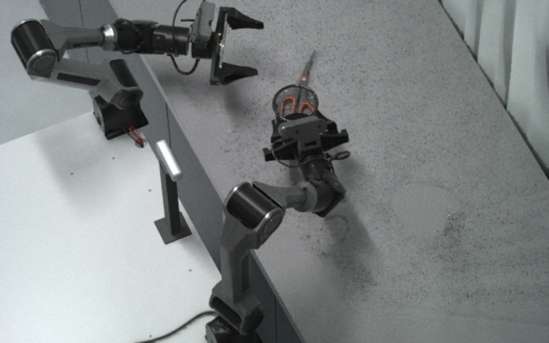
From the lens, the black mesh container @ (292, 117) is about 4.4 meters away.
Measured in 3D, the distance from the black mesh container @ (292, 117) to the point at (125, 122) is 0.4 meters.
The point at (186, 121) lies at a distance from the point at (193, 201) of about 0.4 meters.
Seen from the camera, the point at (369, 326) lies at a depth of 4.2 meters.
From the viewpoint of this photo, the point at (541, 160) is 4.6 meters away.
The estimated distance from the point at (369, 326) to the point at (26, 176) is 0.8 meters.
